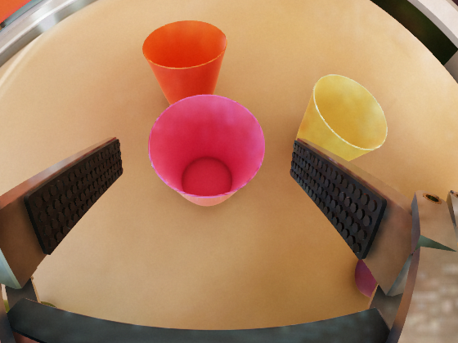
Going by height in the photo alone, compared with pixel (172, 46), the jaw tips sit lower.
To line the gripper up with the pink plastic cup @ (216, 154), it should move 0.9 centimetres right and 2.8 centimetres down.
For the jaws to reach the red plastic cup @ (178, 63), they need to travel 3.4 centimetres left, 6.9 centimetres up and 14.0 centimetres forward.
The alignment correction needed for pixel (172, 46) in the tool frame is 3.8 centimetres left and 8.7 centimetres up.
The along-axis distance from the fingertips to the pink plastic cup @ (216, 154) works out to 8.8 centimetres.
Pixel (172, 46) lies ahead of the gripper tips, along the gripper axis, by 12.1 centimetres.
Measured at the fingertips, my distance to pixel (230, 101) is 4.8 centimetres.
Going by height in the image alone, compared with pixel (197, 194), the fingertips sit higher.
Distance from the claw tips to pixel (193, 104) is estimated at 5.0 centimetres.
